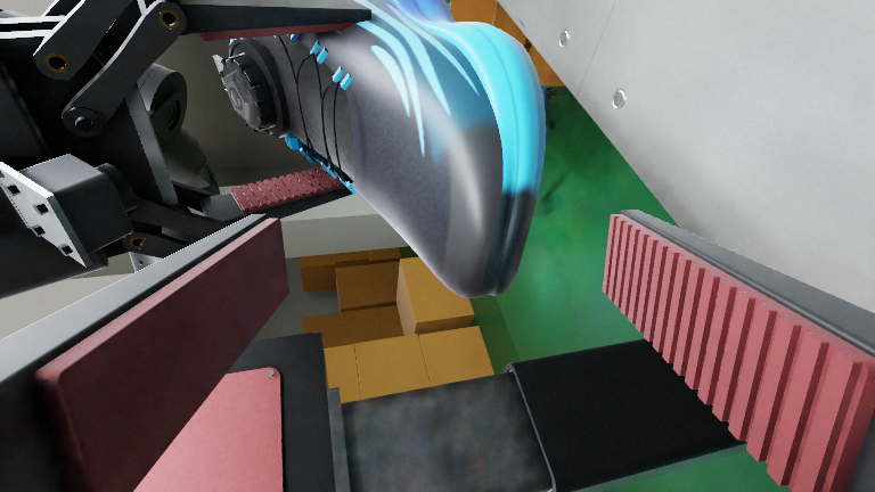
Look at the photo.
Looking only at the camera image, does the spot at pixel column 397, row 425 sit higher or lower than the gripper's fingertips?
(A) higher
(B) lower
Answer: (B) lower
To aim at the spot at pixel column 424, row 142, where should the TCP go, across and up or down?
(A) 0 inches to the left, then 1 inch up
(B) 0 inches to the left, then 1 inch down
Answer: (A) 0 inches to the left, then 1 inch up
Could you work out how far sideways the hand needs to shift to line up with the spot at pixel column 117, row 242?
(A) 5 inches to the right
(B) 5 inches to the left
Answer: (B) 5 inches to the left
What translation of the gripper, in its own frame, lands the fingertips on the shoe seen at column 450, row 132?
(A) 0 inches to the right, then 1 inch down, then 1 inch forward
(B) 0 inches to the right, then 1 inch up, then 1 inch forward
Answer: (B) 0 inches to the right, then 1 inch up, then 1 inch forward
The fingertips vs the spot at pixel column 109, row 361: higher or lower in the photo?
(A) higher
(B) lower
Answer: (A) higher
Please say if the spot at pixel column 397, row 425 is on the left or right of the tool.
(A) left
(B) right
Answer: (A) left
